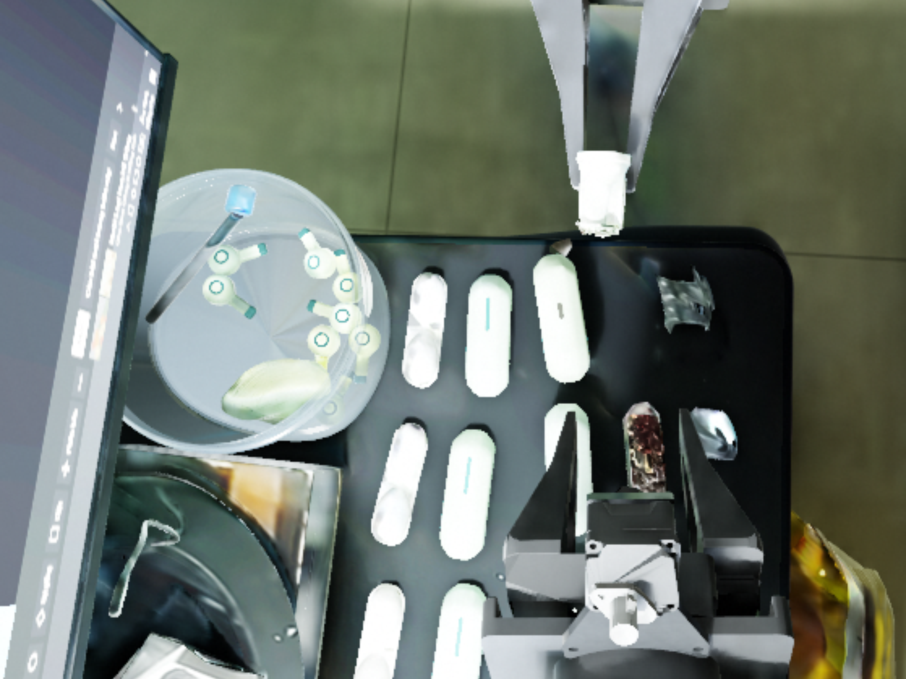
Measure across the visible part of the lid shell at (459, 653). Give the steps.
Actual size: about 2.0 cm
Edge pixels: (436, 651), (480, 656)
Size in pixels = sqrt((480 - 436)^2 + (656 - 651)^2) = 44 px
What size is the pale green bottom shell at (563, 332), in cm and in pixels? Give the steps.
Actual size: about 6.1 cm
Edge pixels: (552, 254), (570, 382)
Size in pixels = sqrt((570 - 552)^2 + (382 - 254)^2) = 129 px
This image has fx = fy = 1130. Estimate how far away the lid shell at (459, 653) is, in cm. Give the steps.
Depth = focal length * actual size / size in pixels = 1130 * 2.0 / 44 = 51.4 cm
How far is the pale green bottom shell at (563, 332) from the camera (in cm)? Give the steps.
Depth = focal length * actual size / size in pixels = 1130 * 6.1 / 129 = 53.4 cm
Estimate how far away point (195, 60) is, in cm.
89.9
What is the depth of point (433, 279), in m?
0.56
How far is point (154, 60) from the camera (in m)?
0.44
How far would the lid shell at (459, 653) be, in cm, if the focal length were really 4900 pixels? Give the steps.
Depth = focal length * actual size / size in pixels = 4900 * 2.0 / 44 = 222.7 cm
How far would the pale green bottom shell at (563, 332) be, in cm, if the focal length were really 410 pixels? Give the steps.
Depth = focal length * actual size / size in pixels = 410 * 6.1 / 129 = 19.4 cm
